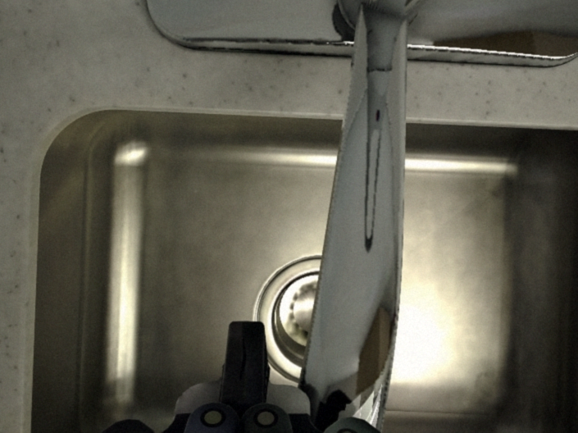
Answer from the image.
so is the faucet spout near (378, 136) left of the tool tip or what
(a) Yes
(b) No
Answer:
b
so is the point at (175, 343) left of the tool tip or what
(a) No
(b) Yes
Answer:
b
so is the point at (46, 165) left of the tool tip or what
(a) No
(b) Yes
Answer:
b
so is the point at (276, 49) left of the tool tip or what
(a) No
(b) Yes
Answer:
a
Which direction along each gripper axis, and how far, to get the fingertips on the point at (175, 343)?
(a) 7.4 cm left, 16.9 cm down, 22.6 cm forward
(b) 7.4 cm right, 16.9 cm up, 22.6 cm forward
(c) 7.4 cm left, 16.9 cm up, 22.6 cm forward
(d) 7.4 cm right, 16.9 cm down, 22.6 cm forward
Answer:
a
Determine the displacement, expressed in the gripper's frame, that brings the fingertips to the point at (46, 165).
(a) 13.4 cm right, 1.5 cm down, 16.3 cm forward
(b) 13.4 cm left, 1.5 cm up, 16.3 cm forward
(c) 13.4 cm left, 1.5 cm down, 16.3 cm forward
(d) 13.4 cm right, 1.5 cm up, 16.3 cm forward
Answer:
b
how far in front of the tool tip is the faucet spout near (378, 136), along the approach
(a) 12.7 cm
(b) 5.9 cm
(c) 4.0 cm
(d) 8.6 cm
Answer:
c
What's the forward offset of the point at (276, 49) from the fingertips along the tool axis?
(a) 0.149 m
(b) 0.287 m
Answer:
a
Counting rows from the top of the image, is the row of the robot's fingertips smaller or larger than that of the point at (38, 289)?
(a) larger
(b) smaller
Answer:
a
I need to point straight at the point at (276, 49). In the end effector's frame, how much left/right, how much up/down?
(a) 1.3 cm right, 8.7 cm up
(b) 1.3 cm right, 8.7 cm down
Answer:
a
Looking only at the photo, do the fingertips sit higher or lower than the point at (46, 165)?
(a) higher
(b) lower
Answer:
b
